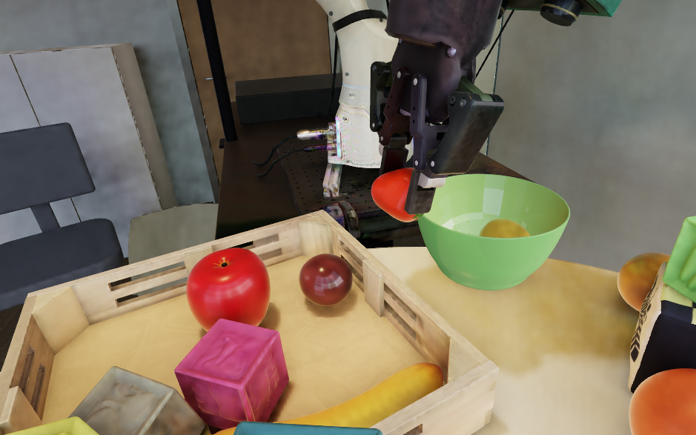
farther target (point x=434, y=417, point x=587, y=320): point x=587, y=320
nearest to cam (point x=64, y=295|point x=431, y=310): point x=431, y=310
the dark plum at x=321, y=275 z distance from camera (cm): 36.6
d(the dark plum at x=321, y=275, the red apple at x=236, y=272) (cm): 7.8
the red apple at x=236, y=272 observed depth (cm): 33.2
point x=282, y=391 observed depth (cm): 30.4
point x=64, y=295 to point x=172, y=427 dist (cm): 20.0
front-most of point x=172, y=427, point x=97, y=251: point x=172, y=427
